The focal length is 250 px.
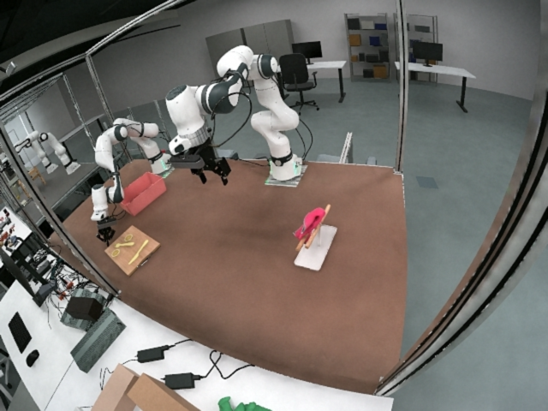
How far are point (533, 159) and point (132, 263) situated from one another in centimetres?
139.8

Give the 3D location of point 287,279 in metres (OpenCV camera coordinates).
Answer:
(0.051, 0.284, 0.950)

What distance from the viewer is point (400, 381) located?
16.18 inches

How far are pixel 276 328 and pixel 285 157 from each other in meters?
0.870

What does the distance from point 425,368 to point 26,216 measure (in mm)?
2350

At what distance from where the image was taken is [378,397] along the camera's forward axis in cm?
55.3

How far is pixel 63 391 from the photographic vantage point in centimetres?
60.9

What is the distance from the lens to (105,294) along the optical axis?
1024 millimetres

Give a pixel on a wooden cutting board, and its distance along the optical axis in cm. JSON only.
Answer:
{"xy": [128, 250], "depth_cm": 121.3}

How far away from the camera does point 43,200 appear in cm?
66.0

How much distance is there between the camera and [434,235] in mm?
1817

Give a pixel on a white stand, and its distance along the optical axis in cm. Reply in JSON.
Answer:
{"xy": [326, 234], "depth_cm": 108.7}

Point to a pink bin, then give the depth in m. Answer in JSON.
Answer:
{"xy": [157, 187], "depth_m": 1.566}

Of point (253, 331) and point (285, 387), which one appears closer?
point (285, 387)

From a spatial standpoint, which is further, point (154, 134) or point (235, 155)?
point (235, 155)

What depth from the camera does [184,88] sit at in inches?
24.78

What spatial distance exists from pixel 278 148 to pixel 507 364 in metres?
1.976

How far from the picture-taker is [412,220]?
78.74 inches

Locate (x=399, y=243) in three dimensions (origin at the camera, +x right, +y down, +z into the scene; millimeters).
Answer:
(523, 159, 968)

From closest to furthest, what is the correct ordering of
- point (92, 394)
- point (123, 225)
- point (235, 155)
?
point (92, 394)
point (123, 225)
point (235, 155)
